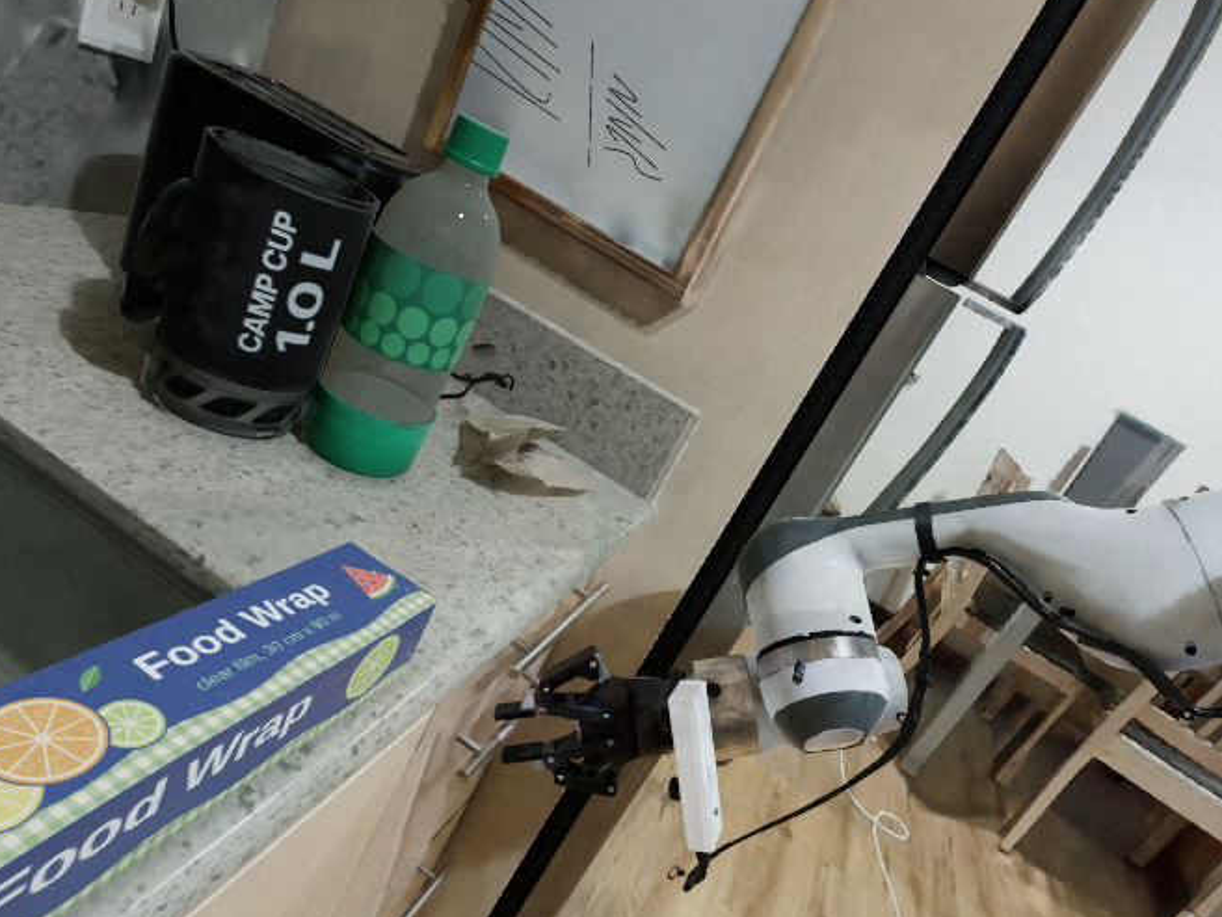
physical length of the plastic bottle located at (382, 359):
8.8 in
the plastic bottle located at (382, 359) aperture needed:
3.3 in
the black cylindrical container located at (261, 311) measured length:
7.8 in
